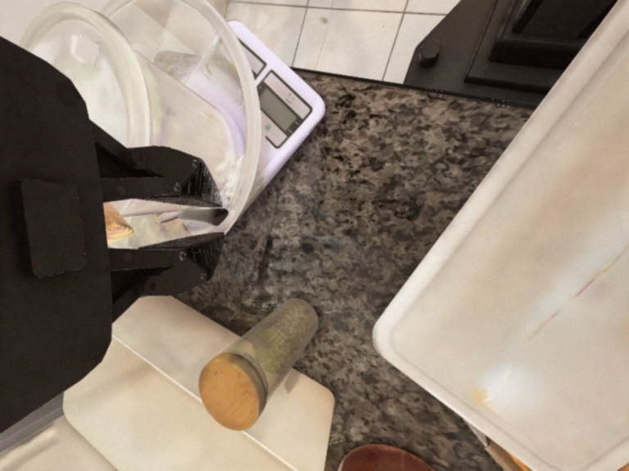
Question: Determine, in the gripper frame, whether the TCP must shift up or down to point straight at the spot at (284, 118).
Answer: Up.

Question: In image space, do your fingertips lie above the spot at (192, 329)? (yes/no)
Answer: Yes.

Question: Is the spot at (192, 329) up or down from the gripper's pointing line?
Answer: Down.

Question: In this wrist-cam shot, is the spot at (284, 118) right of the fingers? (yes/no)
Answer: Yes.

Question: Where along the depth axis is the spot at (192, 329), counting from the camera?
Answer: 301 mm.

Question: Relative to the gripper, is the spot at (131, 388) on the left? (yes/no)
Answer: Yes.

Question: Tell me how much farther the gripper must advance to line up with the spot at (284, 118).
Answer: 65 mm.

